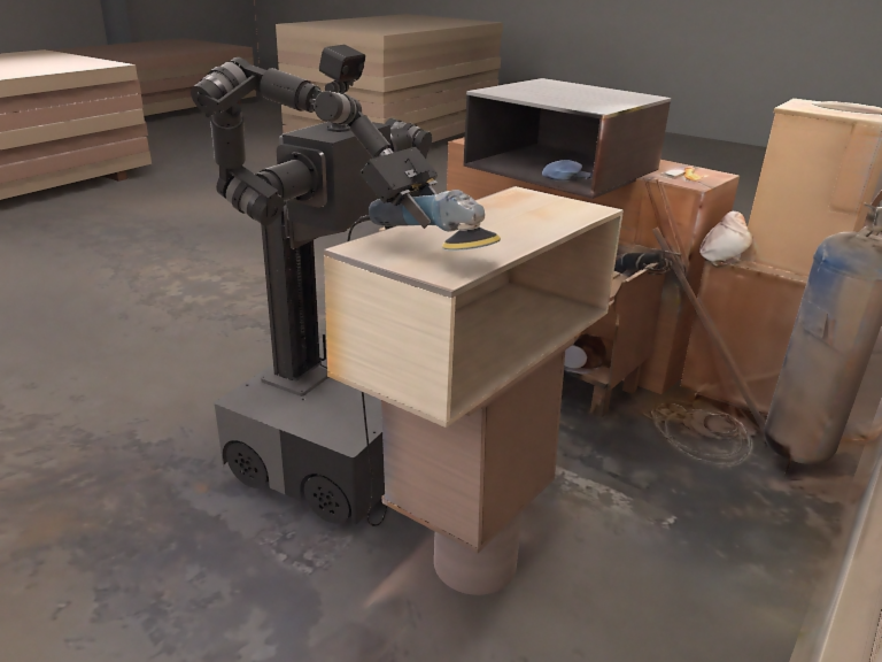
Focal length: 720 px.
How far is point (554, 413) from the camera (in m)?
2.07
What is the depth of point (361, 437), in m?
2.27
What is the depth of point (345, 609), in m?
2.09
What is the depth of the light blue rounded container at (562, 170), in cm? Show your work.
Real span: about 14.3 cm
Edges: (543, 170), (579, 170)
Span in pixels = 579 - 543 = 36 px
Distance = focal length * real span / span in pixels = 720 * 14.3 / 36 = 286.0 cm
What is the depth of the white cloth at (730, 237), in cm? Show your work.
Real span: about 19.6 cm
Edges: (708, 260), (745, 223)
Span in pixels = sqrt((745 - 708)^2 + (260 - 223)^2) = 52 px
Distance = focal length * real span / span in pixels = 720 * 19.6 / 52 = 271.4 cm
